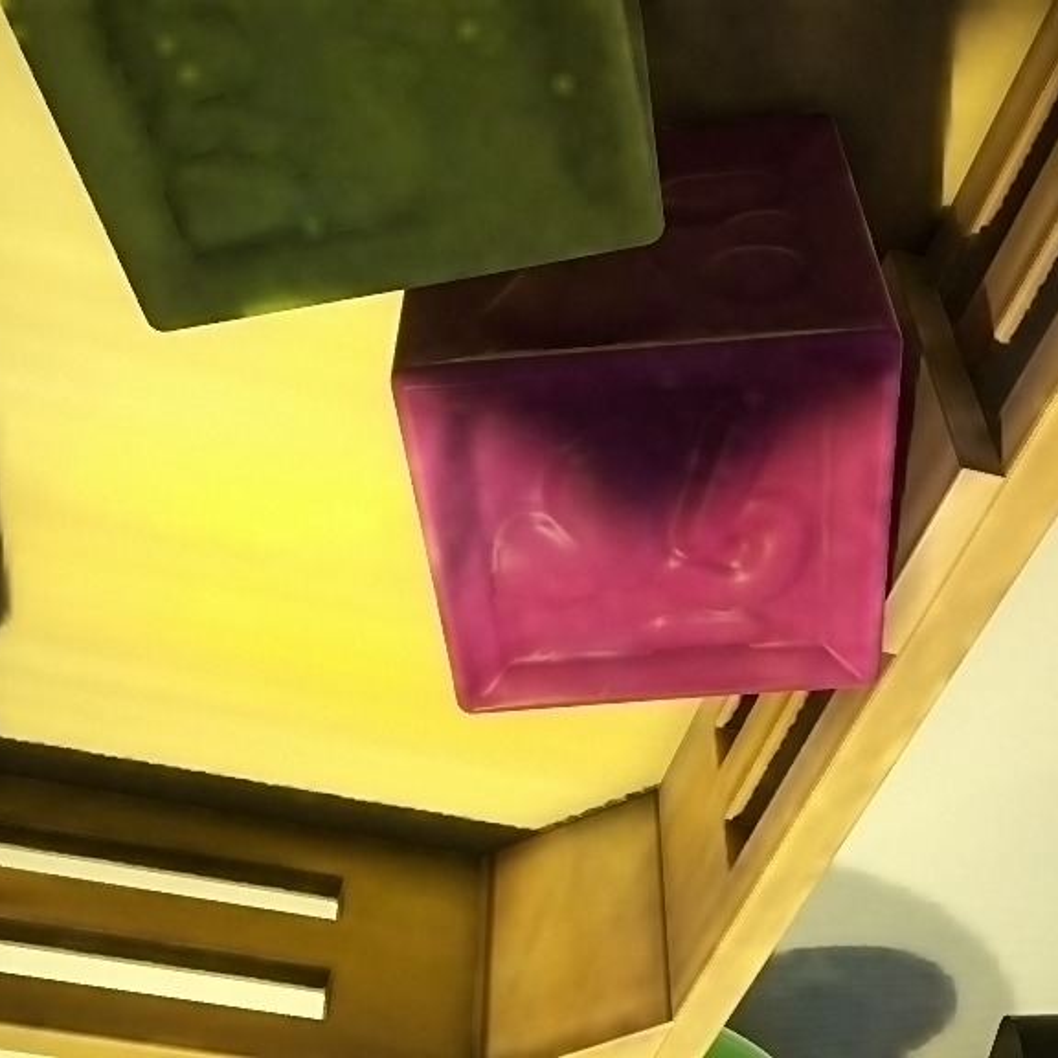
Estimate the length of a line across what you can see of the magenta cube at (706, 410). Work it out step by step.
Physical size ≈ 5.3 cm
Endpoints: (402, 436), (900, 394)
Size in the image = √((900 - 402)² + (436 - 394)²) = 500 px
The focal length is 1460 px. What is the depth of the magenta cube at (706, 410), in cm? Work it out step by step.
Depth = focal length · physical size / size in the image = 1460 · 5.3 / 500 = 15.5 cm
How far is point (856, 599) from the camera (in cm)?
17.4
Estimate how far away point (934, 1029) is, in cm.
34.1
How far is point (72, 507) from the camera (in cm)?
23.5
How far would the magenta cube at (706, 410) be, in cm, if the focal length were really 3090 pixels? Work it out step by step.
Depth = focal length · physical size / size in the image = 3090 · 5.3 / 500 = 32.8 cm
